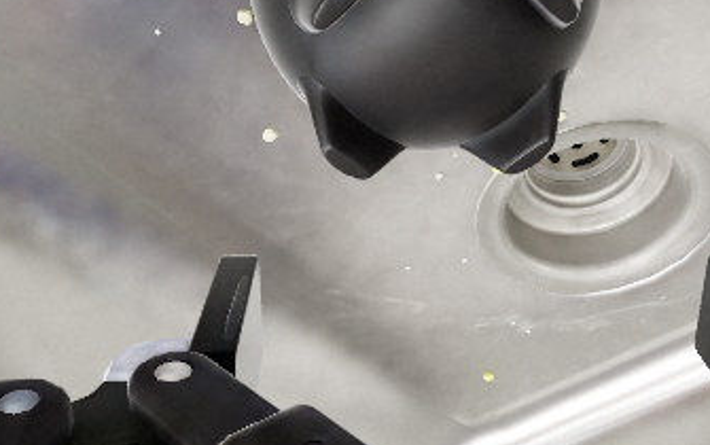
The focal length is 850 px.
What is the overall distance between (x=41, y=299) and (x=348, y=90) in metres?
0.170

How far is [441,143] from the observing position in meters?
0.281

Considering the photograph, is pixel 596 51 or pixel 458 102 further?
pixel 596 51

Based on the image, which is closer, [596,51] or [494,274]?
[596,51]

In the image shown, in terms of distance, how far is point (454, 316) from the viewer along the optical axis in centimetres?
43.3

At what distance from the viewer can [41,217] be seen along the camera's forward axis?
1.180 feet

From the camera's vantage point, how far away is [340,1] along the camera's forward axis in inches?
8.94

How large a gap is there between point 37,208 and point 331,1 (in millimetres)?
189

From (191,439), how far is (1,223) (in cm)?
27.9

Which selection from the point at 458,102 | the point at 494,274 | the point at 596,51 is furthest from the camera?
the point at 494,274

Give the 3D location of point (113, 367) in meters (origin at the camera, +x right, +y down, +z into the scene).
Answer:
(-0.035, 0.021, 0.126)

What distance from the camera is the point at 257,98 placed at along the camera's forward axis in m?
0.331

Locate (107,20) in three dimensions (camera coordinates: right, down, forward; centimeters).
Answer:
(-8.8, -7.2, 30.4)

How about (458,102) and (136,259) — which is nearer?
(458,102)

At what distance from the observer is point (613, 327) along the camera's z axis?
1.446 feet

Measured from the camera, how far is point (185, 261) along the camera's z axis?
39.4 centimetres

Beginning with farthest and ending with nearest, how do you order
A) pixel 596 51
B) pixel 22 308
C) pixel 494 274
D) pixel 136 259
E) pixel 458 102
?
pixel 494 274
pixel 136 259
pixel 22 308
pixel 596 51
pixel 458 102

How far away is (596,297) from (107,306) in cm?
23.6

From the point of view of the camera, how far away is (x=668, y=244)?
0.403 meters

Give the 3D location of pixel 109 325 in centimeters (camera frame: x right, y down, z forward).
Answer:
(-10.6, 4.4, 37.2)

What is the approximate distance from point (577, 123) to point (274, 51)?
0.137 m

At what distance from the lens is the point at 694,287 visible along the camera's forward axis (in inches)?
16.46

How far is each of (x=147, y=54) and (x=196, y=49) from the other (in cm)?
1.8
